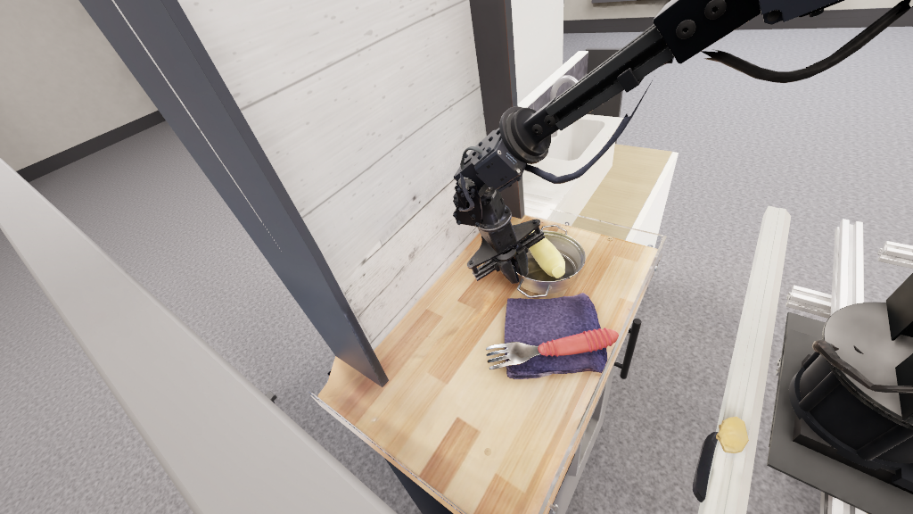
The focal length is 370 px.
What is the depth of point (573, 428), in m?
0.359
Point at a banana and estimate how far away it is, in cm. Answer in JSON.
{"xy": [549, 257], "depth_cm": 48.0}
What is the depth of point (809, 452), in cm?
30.9
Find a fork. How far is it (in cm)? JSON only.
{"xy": [607, 339], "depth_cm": 39.7}
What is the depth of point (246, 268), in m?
1.641
